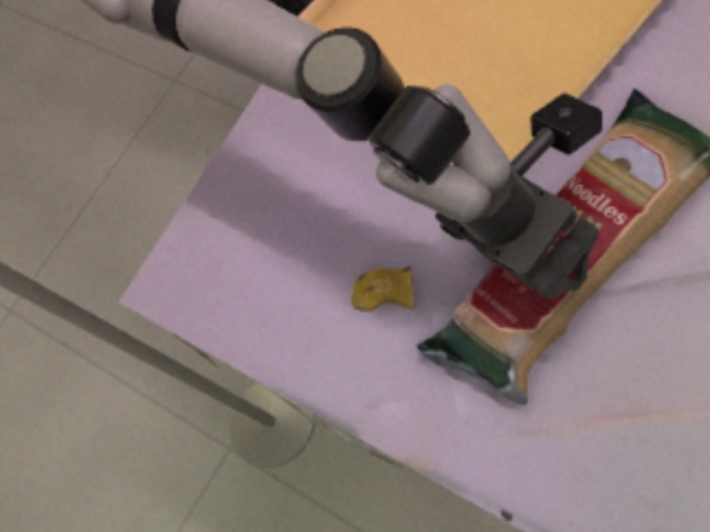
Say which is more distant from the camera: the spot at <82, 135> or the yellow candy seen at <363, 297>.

That would be the spot at <82, 135>.

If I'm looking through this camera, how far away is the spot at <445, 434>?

I'd estimate 74.2 cm.

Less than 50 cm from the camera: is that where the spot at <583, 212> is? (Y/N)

N

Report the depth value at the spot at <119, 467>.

Looks like 166.2 cm.

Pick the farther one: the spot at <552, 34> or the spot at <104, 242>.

That's the spot at <104, 242>.

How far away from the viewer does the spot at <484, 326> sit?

The camera is 72.8 cm from the spot at <484, 326>.

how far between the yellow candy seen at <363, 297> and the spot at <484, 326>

I'd say 12.9 cm.

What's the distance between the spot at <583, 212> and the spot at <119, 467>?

Looks like 119.1 cm.

